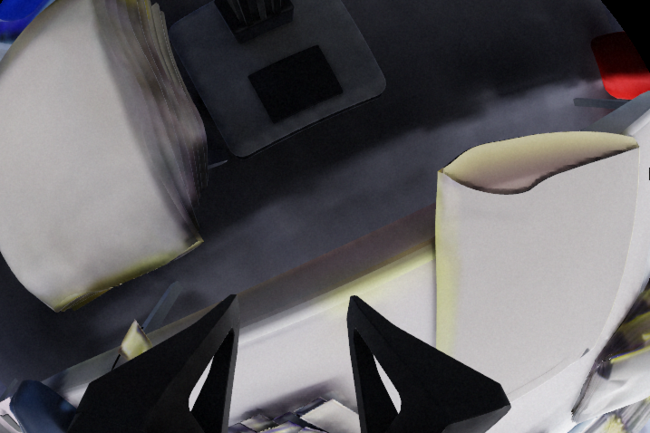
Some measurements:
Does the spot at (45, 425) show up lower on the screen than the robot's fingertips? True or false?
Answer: true
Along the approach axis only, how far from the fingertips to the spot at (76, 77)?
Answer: around 17.4 cm
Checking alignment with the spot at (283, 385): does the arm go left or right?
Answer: left
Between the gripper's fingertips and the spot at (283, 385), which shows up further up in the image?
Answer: the gripper's fingertips
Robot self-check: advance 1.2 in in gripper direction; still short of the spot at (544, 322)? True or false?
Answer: true
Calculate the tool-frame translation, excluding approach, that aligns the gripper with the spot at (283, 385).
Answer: left: 1.2 cm and down: 14.2 cm
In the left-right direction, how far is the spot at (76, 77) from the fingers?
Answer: left: 24.4 cm
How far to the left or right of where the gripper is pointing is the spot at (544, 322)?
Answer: right: 29.1 cm
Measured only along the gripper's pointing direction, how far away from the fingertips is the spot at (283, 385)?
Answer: around 4.7 cm
